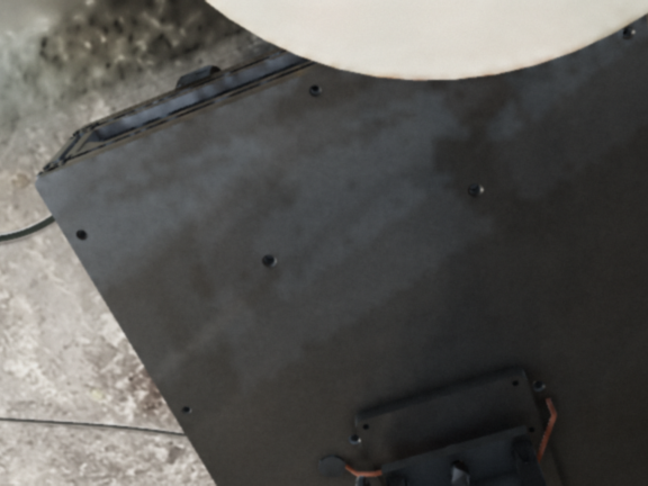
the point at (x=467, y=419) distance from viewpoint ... 73 centimetres.
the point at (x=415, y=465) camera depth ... 70 centimetres.
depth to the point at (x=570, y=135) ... 61 centimetres.
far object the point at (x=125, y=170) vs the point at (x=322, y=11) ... The point at (x=125, y=170).
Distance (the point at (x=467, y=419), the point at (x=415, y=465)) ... 7 centimetres.
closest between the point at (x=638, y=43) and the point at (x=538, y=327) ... The point at (x=638, y=43).
